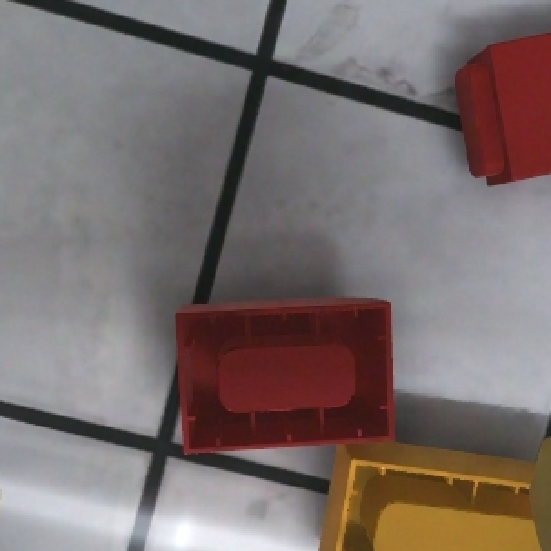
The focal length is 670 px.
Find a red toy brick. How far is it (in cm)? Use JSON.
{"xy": [319, 355], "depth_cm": 14.8}
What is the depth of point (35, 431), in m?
0.170
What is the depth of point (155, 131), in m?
0.165
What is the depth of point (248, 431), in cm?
15.9
